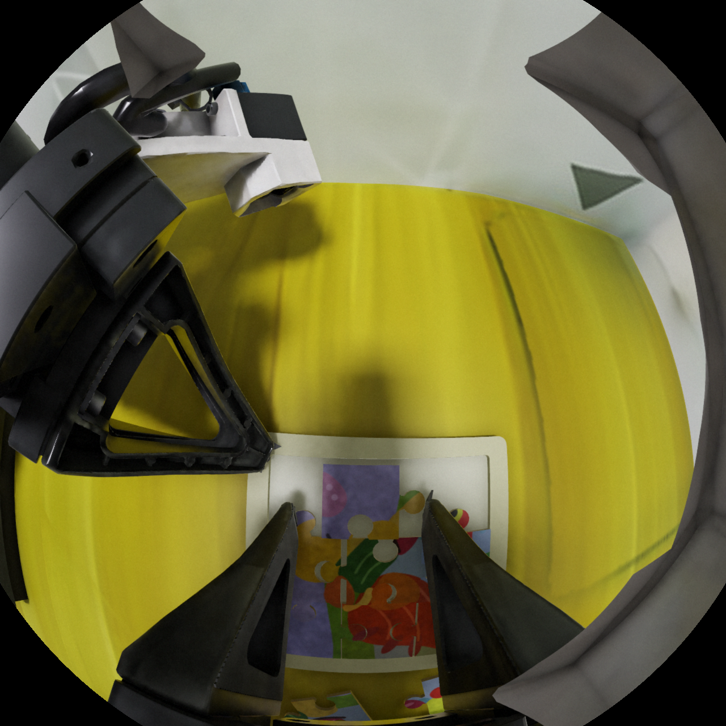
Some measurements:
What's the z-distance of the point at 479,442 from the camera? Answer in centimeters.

11.2 centimeters

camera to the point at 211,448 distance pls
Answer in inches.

3.4 inches

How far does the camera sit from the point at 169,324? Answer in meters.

0.062 meters

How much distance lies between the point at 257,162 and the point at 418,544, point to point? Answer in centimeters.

15.1 centimeters

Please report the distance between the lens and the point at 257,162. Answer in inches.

3.1 inches

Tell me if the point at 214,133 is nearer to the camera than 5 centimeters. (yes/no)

no

